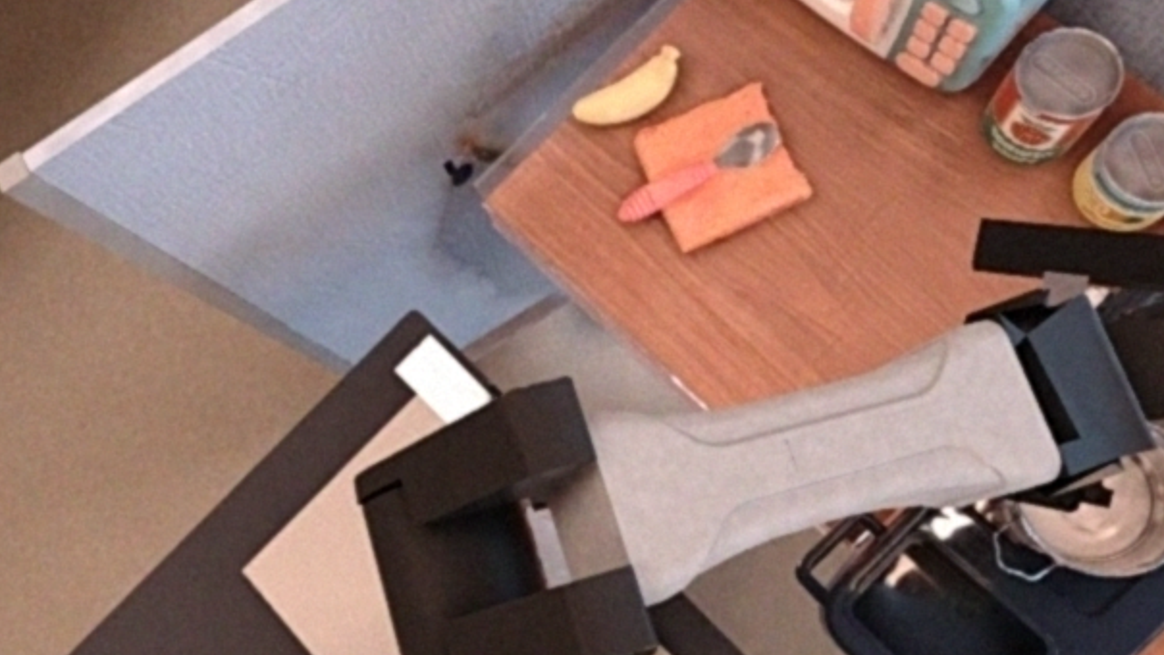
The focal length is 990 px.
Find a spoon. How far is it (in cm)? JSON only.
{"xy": [766, 135], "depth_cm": 76.8}
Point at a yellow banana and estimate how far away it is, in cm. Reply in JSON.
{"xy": [600, 103], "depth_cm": 78.5}
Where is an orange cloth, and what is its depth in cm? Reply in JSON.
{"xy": [756, 191], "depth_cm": 76.6}
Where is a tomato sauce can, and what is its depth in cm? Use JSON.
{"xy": [1074, 66], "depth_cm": 67.1}
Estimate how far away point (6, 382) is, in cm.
171.7
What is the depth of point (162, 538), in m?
1.60
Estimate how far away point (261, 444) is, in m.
1.60
